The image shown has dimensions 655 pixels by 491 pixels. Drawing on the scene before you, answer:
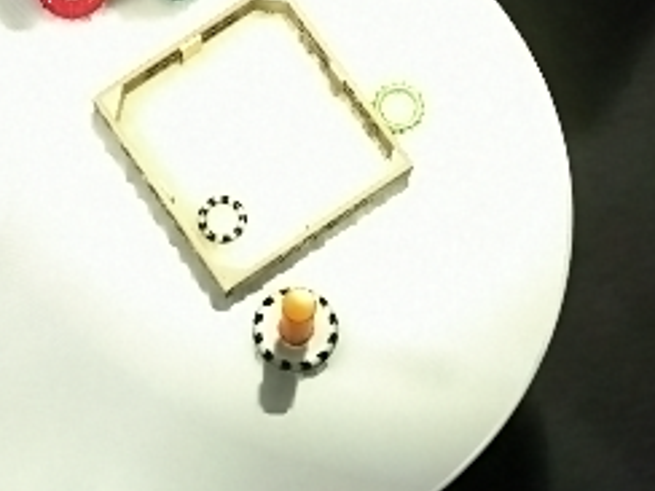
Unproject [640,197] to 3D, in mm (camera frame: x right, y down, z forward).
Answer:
(571, -89, 3396)

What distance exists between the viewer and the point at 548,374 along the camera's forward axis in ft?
10.898

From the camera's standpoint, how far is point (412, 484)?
7.260 ft

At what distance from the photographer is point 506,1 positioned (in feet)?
11.355

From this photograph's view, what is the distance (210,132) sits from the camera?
90.13 inches

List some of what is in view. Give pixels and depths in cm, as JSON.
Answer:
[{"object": "orange post", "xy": [296, 334], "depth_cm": 214.3}, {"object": "red ring", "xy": [49, 1], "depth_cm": 229.4}, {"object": "wooden tray", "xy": [280, 116], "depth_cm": 229.7}]

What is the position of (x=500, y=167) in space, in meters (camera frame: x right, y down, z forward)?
(0.215, -0.097, 2.298)

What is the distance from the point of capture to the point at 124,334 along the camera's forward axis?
88.03 inches

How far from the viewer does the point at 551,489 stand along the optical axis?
3.280 metres

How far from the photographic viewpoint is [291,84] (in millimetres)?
2306

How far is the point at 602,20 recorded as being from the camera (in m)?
3.462
